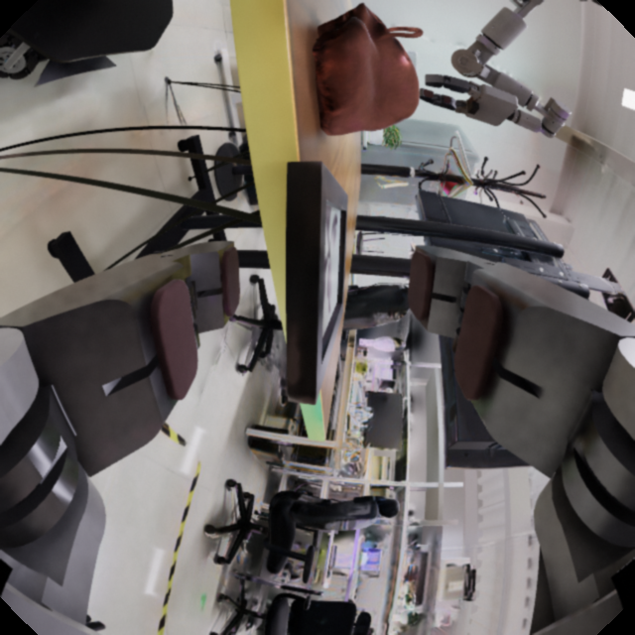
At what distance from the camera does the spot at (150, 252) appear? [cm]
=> about 81.5 centimetres
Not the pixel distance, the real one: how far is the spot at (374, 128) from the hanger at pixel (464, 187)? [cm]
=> about 138.3 centimetres
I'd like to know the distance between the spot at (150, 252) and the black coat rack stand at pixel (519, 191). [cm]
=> about 171.4 centimetres
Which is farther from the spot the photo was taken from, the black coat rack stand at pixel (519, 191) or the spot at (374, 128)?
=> the black coat rack stand at pixel (519, 191)
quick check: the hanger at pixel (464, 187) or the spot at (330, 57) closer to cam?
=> the spot at (330, 57)
